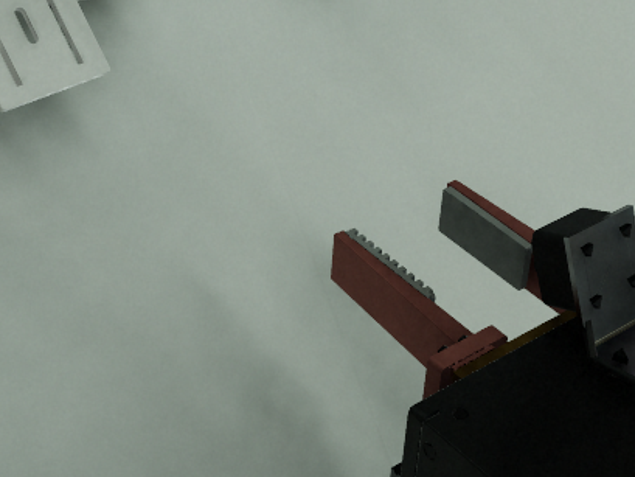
The camera's distance to the surface at 620,123 comes out to 66.2 cm.
From the viewpoint of this photo, the surface at 362,118 is 60.3 cm away.
Relative to the camera, the surface at 409,348 sits at a depth of 50.0 cm.
The distance from the camera to the surface at 418,182 is 60.7 cm.
The surface at 496,271 sits 53.3 cm from the camera.
The surface at 401,0 is more remote from the camera than the surface at 402,341 by 12.4 cm.
The straight-line distance between the surface at 362,118 and the surface at 496,271 is 9.9 cm.
